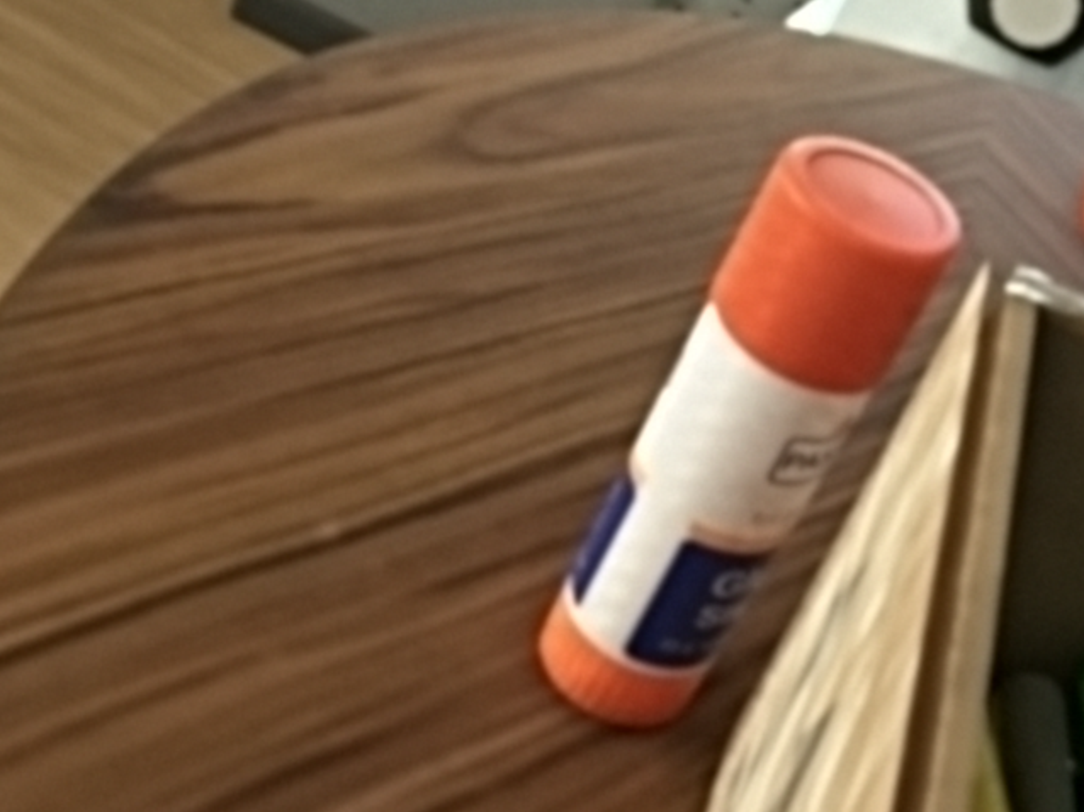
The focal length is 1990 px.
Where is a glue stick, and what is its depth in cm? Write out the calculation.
Location: (673, 580)
Opposite edges: (615, 487), (766, 571)
Span in the image = sqrt((766 - 615)^2 + (571 - 487)^2) = 173 px
Actual span ≈ 2.6 cm
Distance = focal length * actual span / span in the image = 1990 * 2.6 / 173 = 29.9 cm
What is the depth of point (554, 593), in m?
0.332
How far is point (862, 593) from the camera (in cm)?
24.4
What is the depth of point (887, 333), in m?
0.273
